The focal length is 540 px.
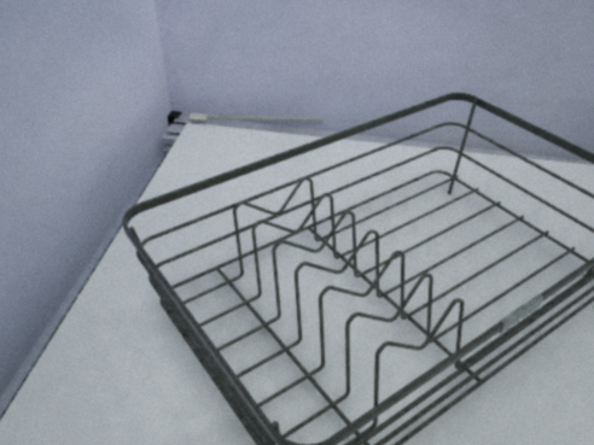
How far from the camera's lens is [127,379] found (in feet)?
1.425

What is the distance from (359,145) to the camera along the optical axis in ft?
2.372

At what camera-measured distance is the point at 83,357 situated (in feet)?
1.475

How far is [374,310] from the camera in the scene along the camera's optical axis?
19.59 inches

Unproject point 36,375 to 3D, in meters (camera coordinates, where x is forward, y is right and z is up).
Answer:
(0.435, -0.209, -0.123)

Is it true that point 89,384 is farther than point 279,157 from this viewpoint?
No

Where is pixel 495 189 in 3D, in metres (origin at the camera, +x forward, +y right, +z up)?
(0.651, 0.239, 0.039)

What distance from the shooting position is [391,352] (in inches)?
18.16

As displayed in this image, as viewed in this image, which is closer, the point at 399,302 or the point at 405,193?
the point at 399,302

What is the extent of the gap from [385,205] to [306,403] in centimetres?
27.3

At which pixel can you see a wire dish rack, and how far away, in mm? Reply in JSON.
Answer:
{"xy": [240, 402], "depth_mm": 331}

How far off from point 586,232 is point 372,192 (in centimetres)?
23.7

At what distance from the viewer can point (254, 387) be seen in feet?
1.415

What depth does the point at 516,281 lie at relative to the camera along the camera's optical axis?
53.1 centimetres

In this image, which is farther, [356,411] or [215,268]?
[215,268]

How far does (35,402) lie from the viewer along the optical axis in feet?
1.367

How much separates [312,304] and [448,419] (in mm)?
154

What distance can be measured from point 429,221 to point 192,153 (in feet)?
1.016
